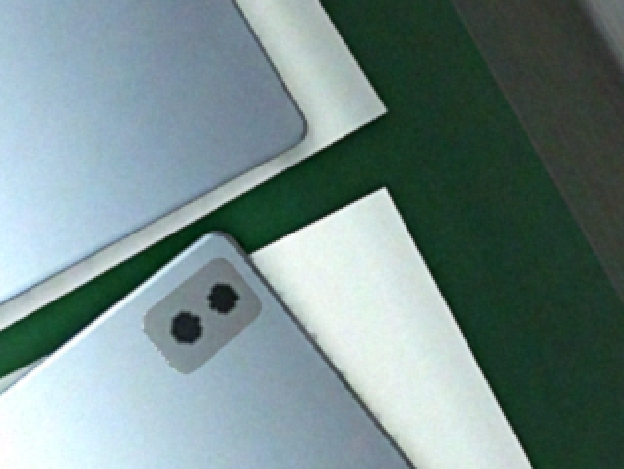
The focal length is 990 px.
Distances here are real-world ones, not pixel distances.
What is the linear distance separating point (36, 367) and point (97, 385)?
0.023 metres

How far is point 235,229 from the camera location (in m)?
0.426

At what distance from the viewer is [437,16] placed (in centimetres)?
47.9

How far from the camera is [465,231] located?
0.460 metres

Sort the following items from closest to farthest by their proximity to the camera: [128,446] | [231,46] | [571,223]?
1. [128,446]
2. [231,46]
3. [571,223]

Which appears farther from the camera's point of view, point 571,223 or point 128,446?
point 571,223

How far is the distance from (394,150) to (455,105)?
0.137ft

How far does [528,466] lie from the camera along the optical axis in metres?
0.444

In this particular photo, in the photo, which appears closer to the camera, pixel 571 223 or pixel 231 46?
pixel 231 46

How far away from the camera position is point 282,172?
1.436 feet

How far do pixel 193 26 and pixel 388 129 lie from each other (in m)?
0.102

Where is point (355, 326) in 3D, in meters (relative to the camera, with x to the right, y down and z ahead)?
(0.019, 0.038, 0.431)

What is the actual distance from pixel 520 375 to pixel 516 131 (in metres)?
0.117

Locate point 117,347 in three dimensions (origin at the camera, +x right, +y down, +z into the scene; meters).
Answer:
(-0.074, 0.042, 0.392)

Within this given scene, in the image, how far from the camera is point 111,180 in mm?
403

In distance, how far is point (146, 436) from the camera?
38.9cm

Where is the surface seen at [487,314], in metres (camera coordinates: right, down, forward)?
(0.081, 0.036, 0.455)

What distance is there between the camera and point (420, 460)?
0.429 m

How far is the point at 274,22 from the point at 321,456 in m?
0.190

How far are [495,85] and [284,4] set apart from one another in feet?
0.372

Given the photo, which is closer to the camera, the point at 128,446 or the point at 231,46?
the point at 128,446

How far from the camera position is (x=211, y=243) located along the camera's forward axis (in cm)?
41.1

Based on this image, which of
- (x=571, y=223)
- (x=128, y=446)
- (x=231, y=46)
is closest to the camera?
(x=128, y=446)
